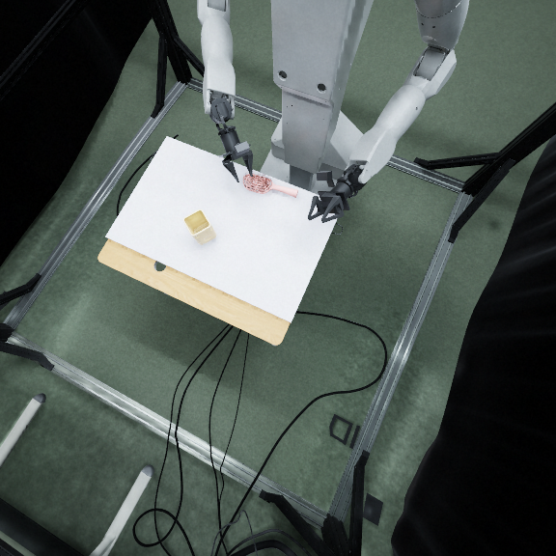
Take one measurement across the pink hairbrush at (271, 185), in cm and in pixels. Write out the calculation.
Real size ≈ 22.1 cm
Endpoints: (243, 181), (298, 190)
Apparent size = √((298 - 243)² + (190 - 181)²) = 56 px
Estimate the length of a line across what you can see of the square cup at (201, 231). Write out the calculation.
Real size ≈ 12.2 cm
Endpoints: (191, 213), (208, 242)
Apparent size = √((208 - 191)² + (242 - 213)²) = 34 px
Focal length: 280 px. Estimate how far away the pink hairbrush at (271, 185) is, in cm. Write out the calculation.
Depth = focal length · real size / apparent size = 280 · 22.1 / 56 = 110.5 cm
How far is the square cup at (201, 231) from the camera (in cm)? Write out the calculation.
Depth = focal length · real size / apparent size = 280 · 12.2 / 34 = 100.5 cm
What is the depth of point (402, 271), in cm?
166.8
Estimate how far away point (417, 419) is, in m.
1.49
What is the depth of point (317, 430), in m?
1.50
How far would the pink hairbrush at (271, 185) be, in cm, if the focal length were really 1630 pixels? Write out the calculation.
Depth = focal length · real size / apparent size = 1630 · 22.1 / 56 = 643.3 cm
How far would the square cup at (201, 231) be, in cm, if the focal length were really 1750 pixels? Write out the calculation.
Depth = focal length · real size / apparent size = 1750 · 12.2 / 34 = 627.9 cm
